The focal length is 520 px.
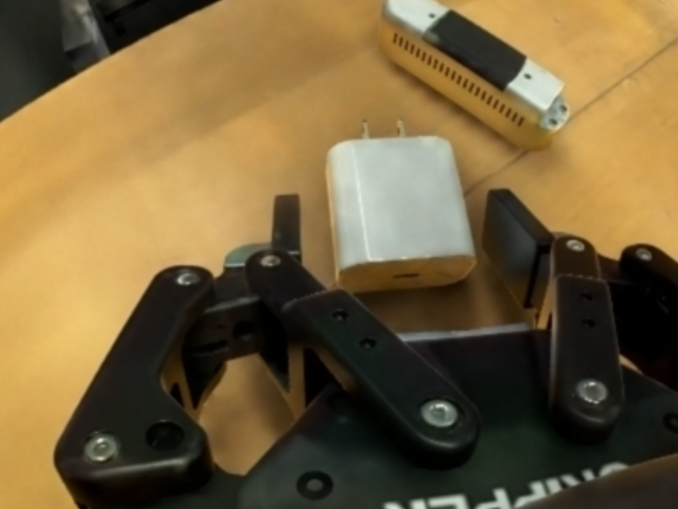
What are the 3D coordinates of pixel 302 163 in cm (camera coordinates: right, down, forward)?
(-1.3, -3.3, 18.7)

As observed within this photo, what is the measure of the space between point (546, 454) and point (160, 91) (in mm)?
191

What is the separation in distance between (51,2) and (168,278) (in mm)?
1584

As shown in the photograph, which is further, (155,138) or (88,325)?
(155,138)

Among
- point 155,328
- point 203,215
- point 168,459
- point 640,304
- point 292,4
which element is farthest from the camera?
point 292,4

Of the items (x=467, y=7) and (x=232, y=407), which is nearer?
(x=232, y=407)

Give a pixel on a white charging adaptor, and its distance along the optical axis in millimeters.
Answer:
(422,241), 149 millimeters

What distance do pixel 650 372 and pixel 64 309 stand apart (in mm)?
180

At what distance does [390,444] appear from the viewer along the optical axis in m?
0.074

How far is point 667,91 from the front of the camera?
0.215m

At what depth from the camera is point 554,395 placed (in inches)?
2.95

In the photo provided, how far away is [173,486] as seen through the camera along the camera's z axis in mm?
69

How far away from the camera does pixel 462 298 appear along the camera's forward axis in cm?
17.1

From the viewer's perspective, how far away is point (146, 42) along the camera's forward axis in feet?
0.685

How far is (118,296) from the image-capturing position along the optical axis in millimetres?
165

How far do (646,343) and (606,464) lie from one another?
0.068 metres

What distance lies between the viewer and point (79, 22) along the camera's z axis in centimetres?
66.7

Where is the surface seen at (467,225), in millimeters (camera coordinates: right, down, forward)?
(39, -8, 155)
